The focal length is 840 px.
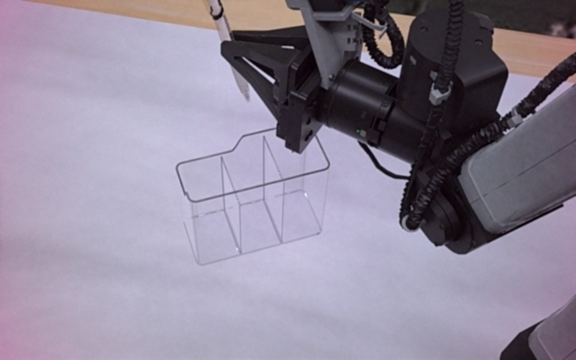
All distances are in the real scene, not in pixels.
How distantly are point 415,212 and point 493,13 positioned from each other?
156.8 centimetres

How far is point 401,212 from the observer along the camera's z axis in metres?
0.61

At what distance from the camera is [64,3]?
1.05m

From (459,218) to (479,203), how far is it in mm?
29

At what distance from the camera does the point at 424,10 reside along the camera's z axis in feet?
6.69

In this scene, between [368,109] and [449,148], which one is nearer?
[449,148]

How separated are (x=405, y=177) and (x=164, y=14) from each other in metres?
0.48

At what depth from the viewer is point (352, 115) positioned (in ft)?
2.08

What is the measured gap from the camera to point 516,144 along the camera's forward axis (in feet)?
1.66

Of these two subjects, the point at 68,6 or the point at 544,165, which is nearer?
the point at 544,165

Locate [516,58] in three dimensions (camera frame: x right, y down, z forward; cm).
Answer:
(27.5, -14.6, 101.2)

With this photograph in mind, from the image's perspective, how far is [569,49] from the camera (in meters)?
1.02

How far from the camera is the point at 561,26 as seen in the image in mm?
2009

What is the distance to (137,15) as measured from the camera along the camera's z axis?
1044 millimetres

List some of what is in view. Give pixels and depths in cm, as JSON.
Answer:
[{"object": "clear plastic pen holder", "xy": [241, 190], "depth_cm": 72.1}]

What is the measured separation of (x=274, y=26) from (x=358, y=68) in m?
0.42

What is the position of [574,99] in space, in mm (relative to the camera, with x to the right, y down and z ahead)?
(150, -42, 440)

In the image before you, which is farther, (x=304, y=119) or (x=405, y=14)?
(x=405, y=14)
